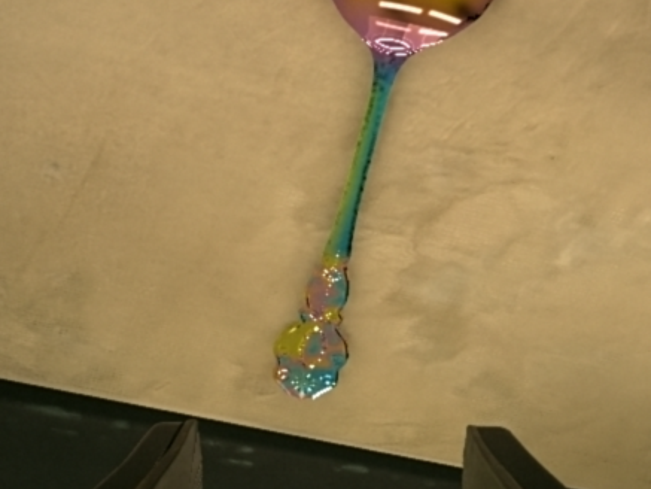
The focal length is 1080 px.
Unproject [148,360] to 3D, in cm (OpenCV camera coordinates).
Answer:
(-6.1, 4.0, 37.1)

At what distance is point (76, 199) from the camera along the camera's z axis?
1.065 ft

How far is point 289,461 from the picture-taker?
0.41 metres

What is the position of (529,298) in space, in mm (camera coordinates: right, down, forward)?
(66, 18, 351)

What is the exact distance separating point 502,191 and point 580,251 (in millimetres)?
36

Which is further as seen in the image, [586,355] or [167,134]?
[586,355]

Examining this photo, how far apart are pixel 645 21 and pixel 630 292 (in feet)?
0.33

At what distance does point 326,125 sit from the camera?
0.31 m

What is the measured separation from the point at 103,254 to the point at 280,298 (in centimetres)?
5.8

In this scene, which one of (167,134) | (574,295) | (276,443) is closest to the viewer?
(167,134)

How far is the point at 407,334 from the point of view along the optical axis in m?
0.36

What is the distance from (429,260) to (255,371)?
0.253 ft

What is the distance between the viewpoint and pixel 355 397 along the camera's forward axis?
383mm

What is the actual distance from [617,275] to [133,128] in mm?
158

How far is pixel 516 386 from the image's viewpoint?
0.38 metres

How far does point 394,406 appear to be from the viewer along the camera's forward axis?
38.6 centimetres

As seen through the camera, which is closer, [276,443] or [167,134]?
[167,134]

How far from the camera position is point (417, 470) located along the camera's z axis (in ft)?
1.36

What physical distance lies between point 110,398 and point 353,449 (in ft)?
0.31

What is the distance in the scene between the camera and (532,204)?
0.33 meters

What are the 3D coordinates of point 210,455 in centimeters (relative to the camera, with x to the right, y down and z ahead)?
(-4.3, 7.9, 40.4)

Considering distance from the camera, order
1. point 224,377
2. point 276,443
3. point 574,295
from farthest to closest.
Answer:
point 276,443 > point 224,377 > point 574,295

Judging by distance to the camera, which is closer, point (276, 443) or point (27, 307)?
point (27, 307)
